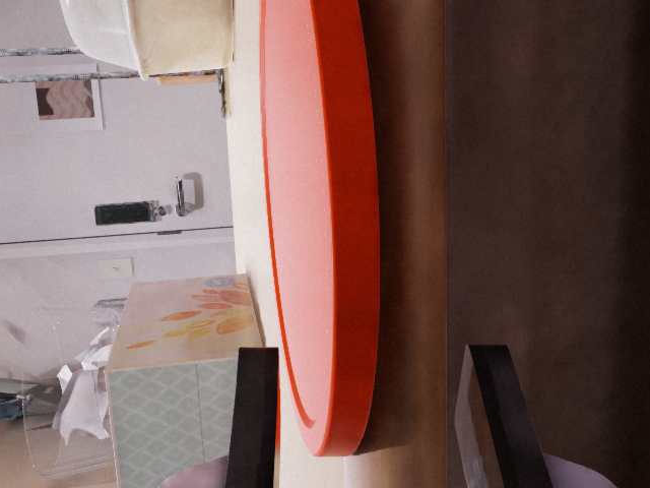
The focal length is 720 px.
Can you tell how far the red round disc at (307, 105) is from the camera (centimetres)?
16.6cm
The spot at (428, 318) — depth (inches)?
6.7in
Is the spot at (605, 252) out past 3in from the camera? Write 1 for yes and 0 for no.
1
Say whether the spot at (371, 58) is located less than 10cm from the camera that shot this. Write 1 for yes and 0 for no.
0
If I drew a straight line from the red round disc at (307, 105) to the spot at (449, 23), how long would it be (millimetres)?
40mm
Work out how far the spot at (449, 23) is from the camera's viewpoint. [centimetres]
17.2cm
